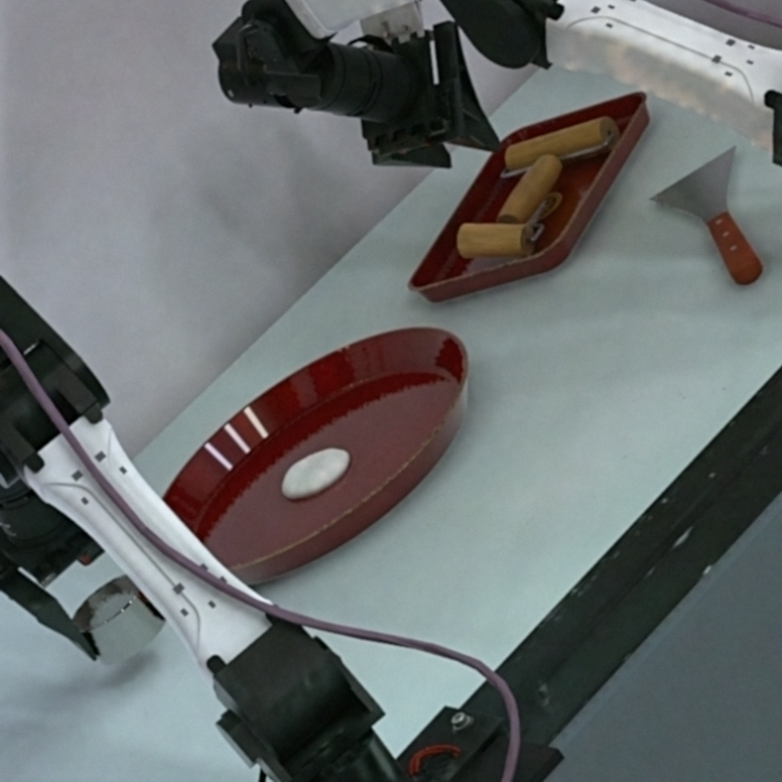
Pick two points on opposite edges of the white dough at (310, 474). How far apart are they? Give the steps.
Actual size ≈ 6.1 cm
Endpoints: (282, 489), (348, 456)
Size in the image = √((348 − 282)² + (489 − 456)²) = 74 px
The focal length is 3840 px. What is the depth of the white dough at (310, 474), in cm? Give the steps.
Distance from the camera = focal length × actual size ÷ size in the image = 3840 × 6.1 ÷ 74 = 316.5 cm
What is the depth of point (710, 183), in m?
3.13
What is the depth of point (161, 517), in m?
2.55
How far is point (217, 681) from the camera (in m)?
2.51
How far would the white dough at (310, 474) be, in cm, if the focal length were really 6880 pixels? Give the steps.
Distance from the camera = focal length × actual size ÷ size in the image = 6880 × 6.1 ÷ 74 = 567.1 cm
